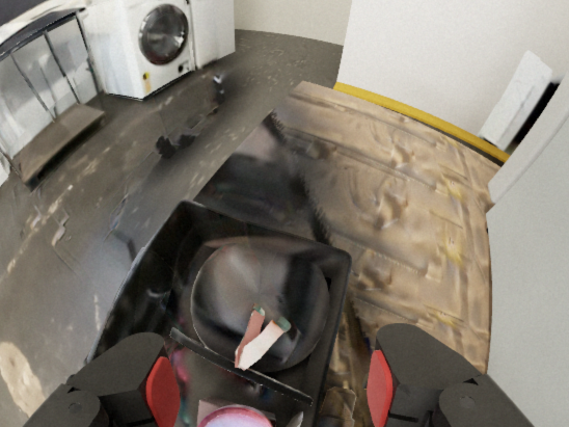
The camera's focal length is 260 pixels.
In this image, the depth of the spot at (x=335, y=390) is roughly 9 inches.
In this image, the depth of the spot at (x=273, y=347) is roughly 10 inches.
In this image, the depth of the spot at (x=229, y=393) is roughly 9 inches.
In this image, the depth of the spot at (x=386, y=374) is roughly 3 inches.
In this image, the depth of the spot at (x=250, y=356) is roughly 8 inches.
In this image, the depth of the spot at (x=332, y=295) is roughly 12 inches.
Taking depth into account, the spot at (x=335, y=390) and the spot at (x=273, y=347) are 3 inches apart.
